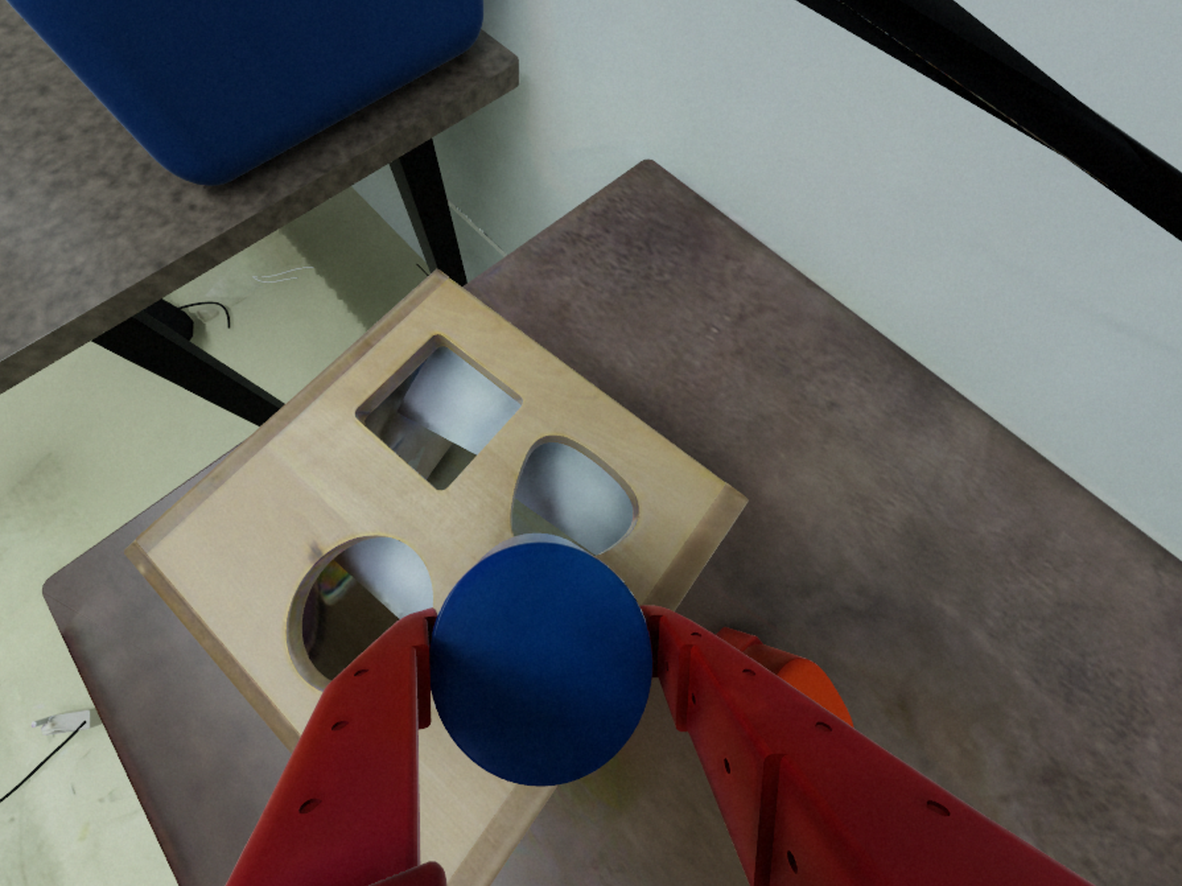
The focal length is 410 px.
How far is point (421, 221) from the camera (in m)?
0.672
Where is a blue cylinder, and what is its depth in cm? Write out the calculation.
Location: (507, 672)
Opposite edges: (457, 581), (623, 746)
Span in the image = √((623 − 457)² + (746 − 581)²) = 234 px
Actual span ≈ 3.7 cm
Distance = focal length × actual span ÷ span in the image = 410 × 3.7 ÷ 234 = 6.5 cm
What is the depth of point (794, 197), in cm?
31.5
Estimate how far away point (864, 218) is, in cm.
28.9
